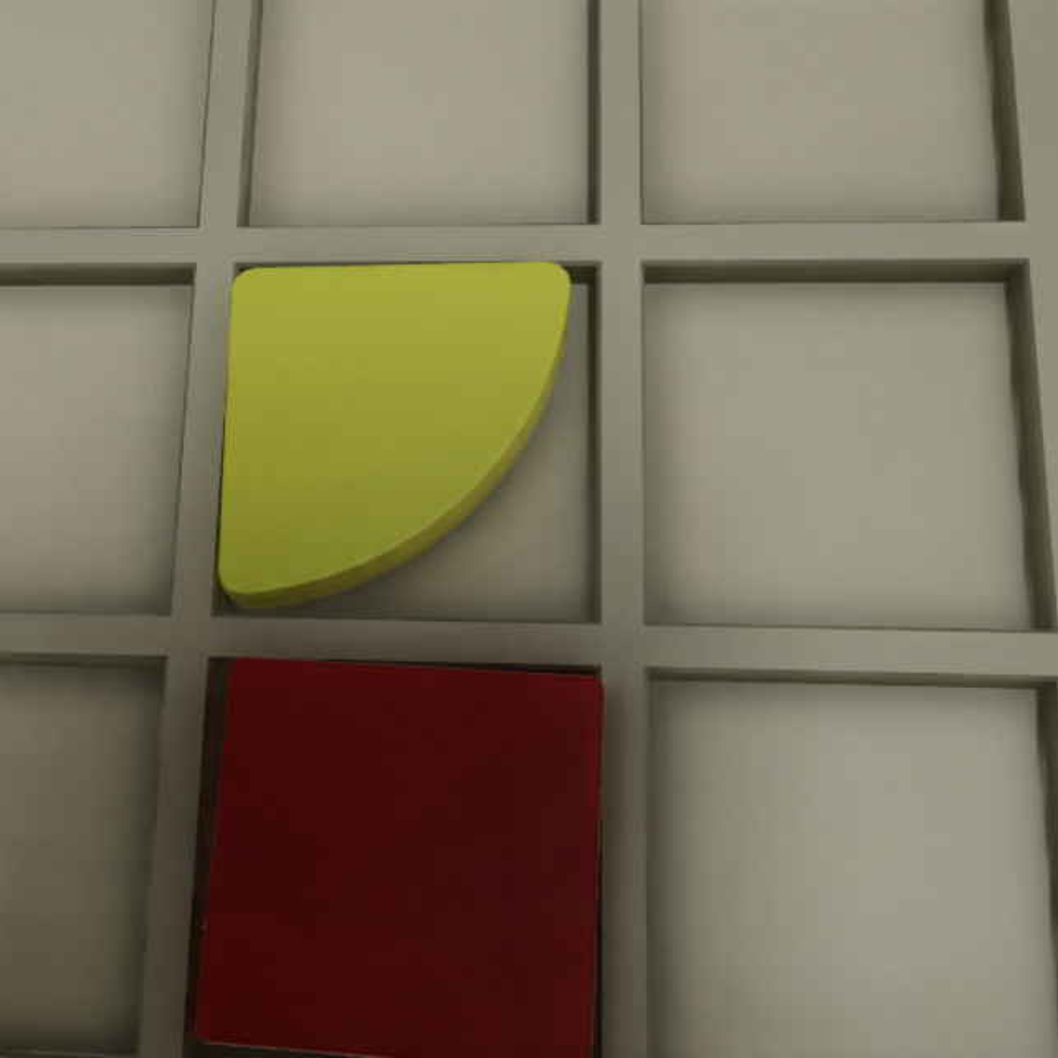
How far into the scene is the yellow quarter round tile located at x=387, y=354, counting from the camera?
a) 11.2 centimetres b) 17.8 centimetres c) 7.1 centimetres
a)

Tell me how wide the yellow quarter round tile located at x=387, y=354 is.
2.1 centimetres.

